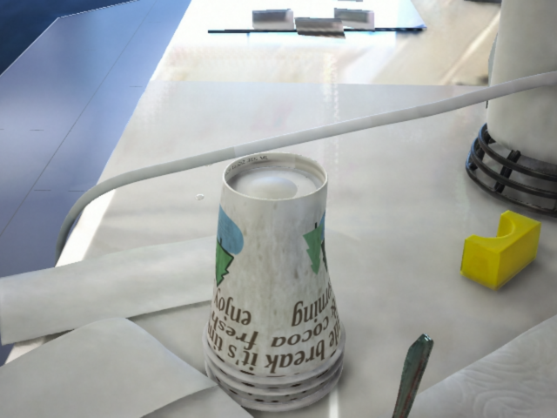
the metal utensil near column 418, row 348 z distance from camera = 0.379 m
the black paper towel holder near column 514, row 155 distance from lens = 0.686 m
farther one between the point at column 309, row 84 and the yellow block near column 498, row 259 = the point at column 309, row 84
